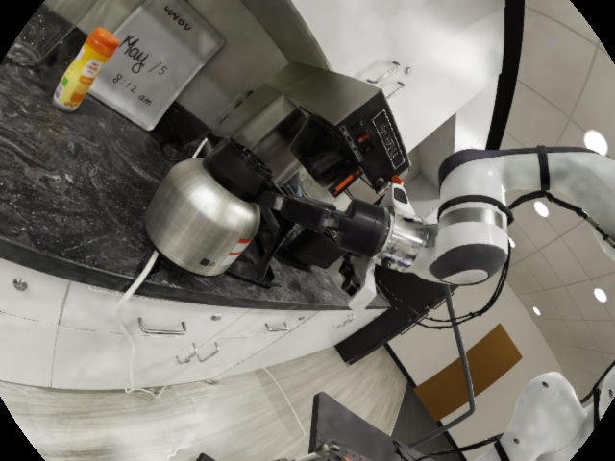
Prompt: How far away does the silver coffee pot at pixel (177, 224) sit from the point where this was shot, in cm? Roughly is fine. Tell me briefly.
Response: 26 cm or so.

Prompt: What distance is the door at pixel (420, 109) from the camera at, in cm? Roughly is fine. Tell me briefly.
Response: The depth is 72 cm.

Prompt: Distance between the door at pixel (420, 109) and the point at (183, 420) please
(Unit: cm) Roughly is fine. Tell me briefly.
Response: Close to 160 cm.

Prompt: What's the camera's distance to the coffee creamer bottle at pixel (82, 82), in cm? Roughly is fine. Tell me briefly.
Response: Approximately 25 cm.

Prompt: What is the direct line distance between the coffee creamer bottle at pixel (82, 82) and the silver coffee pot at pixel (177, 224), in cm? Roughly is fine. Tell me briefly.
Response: roughly 39 cm

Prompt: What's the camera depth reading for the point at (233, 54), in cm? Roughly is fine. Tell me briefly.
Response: Somewhere near 59 cm.

